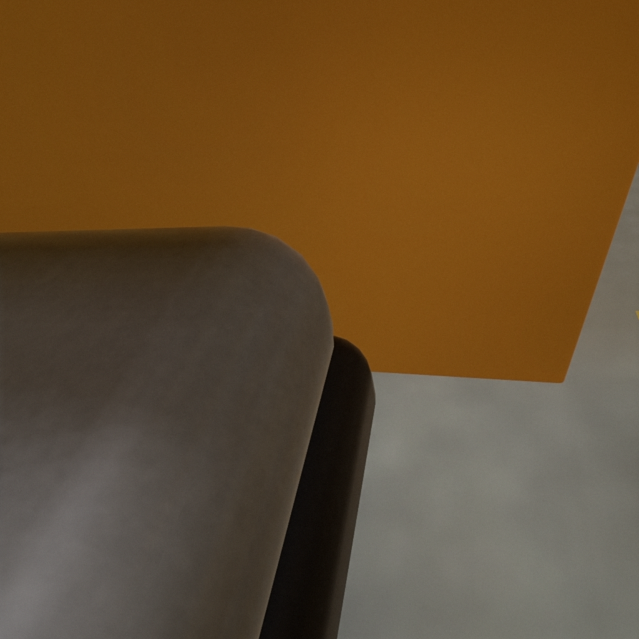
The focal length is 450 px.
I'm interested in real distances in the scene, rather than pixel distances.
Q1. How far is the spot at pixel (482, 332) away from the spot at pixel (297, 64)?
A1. 18.9 cm

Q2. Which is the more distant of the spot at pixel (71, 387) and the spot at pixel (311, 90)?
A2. The spot at pixel (311, 90)

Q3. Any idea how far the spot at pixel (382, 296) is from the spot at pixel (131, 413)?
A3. 19.3 cm

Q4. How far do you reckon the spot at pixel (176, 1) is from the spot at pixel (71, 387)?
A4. 16.1 cm

